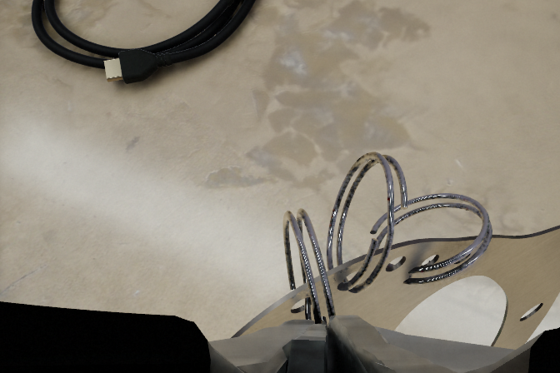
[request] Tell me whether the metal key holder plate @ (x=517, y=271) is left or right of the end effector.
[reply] right
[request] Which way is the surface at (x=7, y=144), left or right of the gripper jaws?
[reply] left
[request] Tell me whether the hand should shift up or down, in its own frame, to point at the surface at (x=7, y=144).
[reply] down
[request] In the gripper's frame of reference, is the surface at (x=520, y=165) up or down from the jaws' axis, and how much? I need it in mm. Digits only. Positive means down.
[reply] 115
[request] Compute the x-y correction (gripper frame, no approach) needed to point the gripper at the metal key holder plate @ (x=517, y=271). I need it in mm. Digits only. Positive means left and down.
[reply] (-44, 35)
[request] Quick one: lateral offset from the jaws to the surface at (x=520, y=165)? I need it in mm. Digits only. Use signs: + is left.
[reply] -107
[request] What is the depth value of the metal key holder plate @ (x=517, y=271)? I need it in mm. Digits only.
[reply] 145
